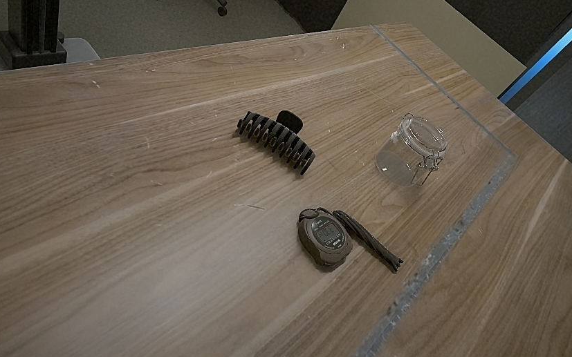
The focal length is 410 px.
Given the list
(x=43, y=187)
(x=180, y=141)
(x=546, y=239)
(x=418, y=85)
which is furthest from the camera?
(x=418, y=85)

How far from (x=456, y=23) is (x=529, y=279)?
1845 mm

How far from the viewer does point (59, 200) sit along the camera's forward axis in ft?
1.281

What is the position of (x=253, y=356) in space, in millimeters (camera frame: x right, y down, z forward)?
(-29, 161, 376)

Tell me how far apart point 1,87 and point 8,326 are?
0.853 feet

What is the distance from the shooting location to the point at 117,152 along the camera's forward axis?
451 mm

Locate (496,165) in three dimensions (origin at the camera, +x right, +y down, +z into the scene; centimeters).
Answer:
(43.2, -2.7, 82.1)

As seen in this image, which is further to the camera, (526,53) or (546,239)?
(526,53)

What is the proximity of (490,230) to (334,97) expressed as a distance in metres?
0.343

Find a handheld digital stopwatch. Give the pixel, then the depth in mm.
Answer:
(329, 234), 481 mm

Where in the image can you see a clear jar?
(418, 134)

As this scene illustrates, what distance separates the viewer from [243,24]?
8.231ft

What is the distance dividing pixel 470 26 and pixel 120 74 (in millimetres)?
2037

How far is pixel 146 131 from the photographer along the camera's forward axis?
0.487 metres

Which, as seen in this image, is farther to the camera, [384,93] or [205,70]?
[384,93]

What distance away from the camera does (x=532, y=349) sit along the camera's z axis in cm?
53.1

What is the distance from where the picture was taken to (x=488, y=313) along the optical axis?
21.21 inches

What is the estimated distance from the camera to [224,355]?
1.199ft

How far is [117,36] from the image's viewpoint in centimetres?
193.2
